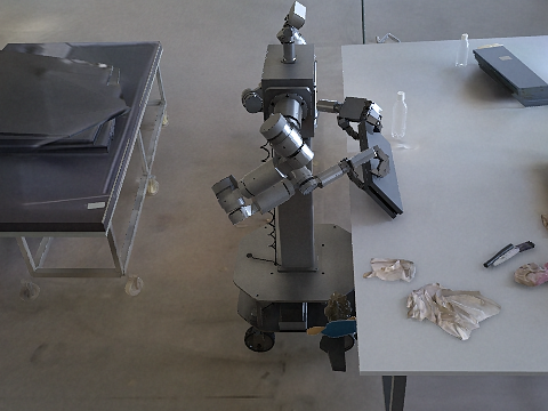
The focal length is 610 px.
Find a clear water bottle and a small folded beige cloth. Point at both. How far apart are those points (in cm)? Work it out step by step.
Clear water bottle: pixel (399, 128), depth ~ 268.7 cm
Small folded beige cloth: pixel (407, 271), depth ~ 200.5 cm
Offset in the image plane ~ 55.8 cm
Depth offset = 268.7 - 200.5 = 68.2 cm
Distance = sqrt(offset in the image plane**2 + depth offset**2) = sqrt(55.8**2 + 68.2**2) = 88.1 cm
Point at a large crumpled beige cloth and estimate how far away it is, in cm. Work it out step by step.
Pixel: (448, 304)
Edge pixels: (412, 291), (482, 320)
Apparent size = sqrt((482 - 412)**2 + (320 - 291)**2) = 76 px
True size ~ 22.6 cm
Depth = focal length * true size / apparent size = 610 * 22.6 / 76 = 181.4 cm
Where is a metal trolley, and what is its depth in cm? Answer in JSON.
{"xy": [70, 272], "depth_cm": 303.8}
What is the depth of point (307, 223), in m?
2.489
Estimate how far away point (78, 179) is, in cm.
304.7
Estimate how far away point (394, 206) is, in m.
2.199
